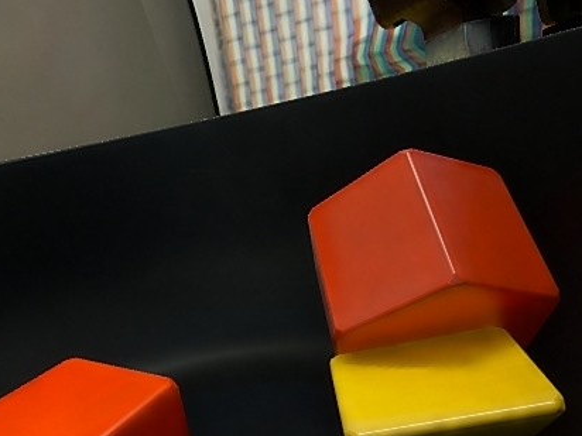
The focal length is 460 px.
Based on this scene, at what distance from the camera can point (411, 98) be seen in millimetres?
119

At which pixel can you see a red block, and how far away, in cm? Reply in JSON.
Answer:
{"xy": [88, 424], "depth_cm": 6.9}

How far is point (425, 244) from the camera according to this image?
0.07 metres

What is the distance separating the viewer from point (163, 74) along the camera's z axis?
1.00 metres

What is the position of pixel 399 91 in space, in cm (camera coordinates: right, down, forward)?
(2.4, -2.7, 12.1)

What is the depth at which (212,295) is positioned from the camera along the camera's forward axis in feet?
0.42

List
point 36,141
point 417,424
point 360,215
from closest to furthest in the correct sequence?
1. point 417,424
2. point 360,215
3. point 36,141

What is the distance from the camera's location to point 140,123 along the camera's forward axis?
0.90m

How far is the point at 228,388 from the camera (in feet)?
0.35

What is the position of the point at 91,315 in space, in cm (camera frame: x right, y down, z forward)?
(-5.5, 2.7, 11.9)

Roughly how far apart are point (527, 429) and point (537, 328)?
21mm

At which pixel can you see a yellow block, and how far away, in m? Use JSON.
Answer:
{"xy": [496, 388], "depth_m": 0.063}

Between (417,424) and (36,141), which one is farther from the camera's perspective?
(36,141)

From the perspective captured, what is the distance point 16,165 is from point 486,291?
114 mm

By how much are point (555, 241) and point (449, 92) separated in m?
0.04

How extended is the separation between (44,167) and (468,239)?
106mm

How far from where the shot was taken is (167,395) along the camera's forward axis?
79mm

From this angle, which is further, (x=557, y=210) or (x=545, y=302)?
(x=557, y=210)

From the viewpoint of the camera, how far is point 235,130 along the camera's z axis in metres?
0.14
